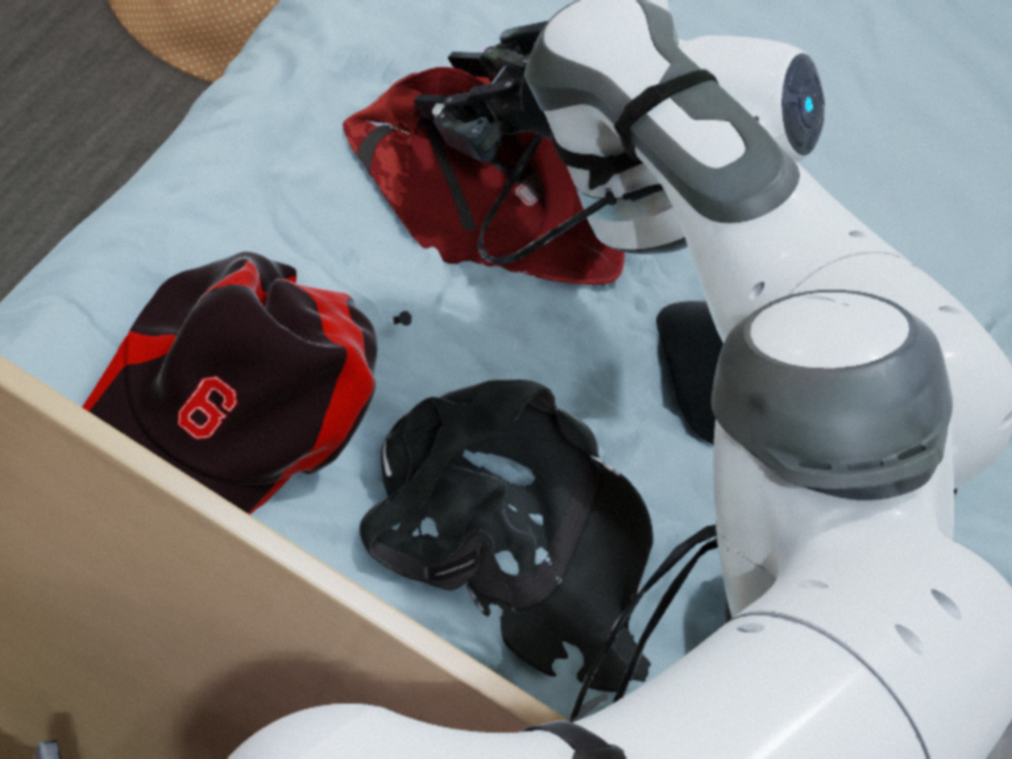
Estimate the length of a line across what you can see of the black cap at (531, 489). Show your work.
Real size ≈ 14.6 cm
Opposite edges: (466, 585), (579, 419)
Size in the image = √((579 - 466)² + (585 - 419)²) = 201 px
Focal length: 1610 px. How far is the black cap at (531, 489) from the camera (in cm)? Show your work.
Depth = focal length × real size / size in the image = 1610 × 14.6 / 201 = 116.9 cm
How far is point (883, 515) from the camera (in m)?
0.682
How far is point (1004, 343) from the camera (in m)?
1.499
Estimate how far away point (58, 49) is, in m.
2.405
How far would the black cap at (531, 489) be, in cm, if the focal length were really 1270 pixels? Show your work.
Depth = focal length × real size / size in the image = 1270 × 14.6 / 201 = 92.2 cm
